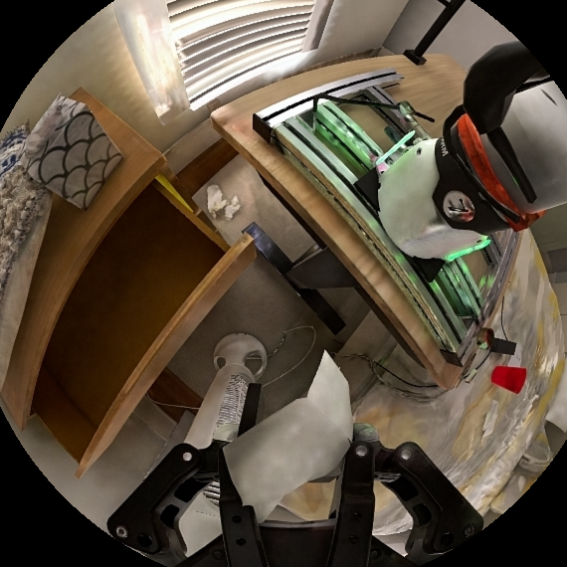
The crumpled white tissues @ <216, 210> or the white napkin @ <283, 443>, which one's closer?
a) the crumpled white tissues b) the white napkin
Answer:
b)
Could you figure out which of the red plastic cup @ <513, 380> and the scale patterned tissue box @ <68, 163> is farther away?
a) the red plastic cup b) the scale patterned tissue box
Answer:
a)
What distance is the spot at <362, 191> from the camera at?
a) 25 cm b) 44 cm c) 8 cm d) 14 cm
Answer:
a)
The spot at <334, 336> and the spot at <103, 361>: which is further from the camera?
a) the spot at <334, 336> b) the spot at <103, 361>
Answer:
a)
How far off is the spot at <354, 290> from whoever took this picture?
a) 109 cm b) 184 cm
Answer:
a)
